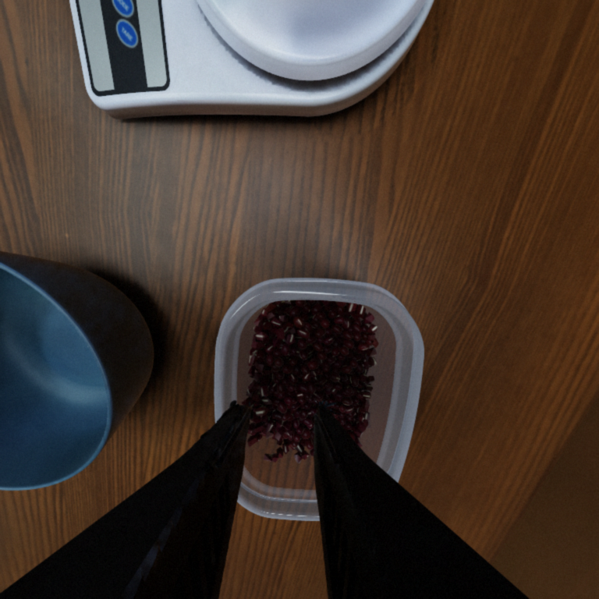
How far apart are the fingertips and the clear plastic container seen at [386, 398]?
7.7 cm
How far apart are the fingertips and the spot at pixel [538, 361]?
26.0 cm
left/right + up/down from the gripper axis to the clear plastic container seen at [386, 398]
6.6 cm right, then 2.1 cm down
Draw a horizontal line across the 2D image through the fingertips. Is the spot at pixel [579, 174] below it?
no
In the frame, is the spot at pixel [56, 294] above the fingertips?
yes
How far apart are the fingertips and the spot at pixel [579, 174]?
28.1 cm
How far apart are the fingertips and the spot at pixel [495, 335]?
21.5 cm
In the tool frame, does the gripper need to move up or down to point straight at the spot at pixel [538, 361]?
down
